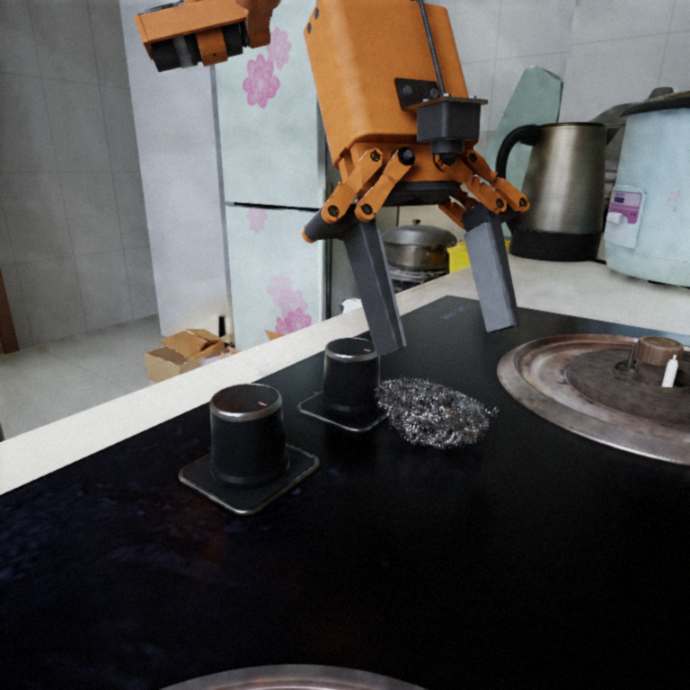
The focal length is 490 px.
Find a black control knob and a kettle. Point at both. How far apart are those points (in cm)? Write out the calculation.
Black control knob: at (252, 460), depth ≈ 23.8 cm
Kettle: at (551, 184), depth ≈ 85.0 cm
Gap across the image ≈ 52.1 cm
Depth gap = 85.0 − 23.8 = 61.2 cm
Total distance = √(gap across the image² + depth gap²) = √(52.1² + 61.2²) = 80.4 cm
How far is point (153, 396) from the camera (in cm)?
35.8
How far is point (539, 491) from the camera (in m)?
0.246
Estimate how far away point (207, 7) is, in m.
0.529
